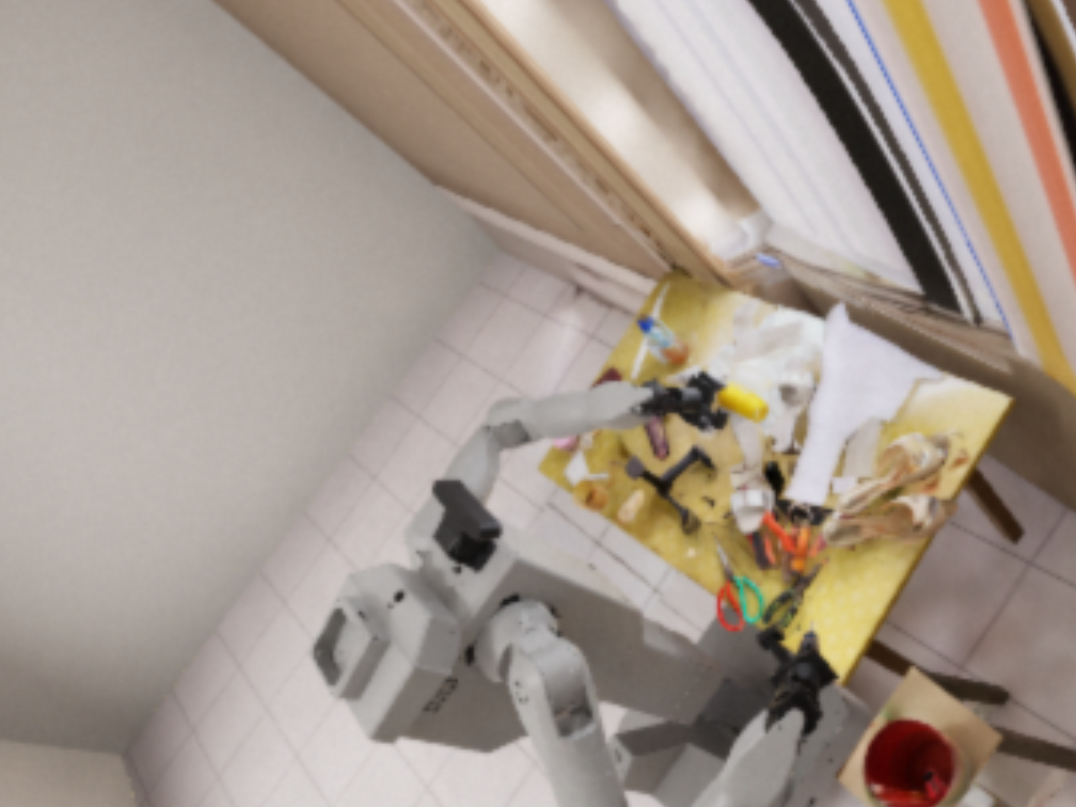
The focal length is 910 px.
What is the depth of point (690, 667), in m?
2.097
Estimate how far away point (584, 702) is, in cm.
161.3
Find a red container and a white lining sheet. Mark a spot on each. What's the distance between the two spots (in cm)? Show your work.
Red container: at (901, 779), depth ≈ 192.1 cm
White lining sheet: at (879, 376), depth ≈ 206.0 cm
Difference across the image ≈ 85.4 cm
Depth difference = 206.0 - 192.1 = 13.9 cm
Distance = √(difference across the image² + depth difference²) = √(85.4² + 13.9²) = 86.5 cm
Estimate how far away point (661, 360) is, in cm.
242.8
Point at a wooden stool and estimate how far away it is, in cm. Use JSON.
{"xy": [975, 734], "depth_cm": 190.7}
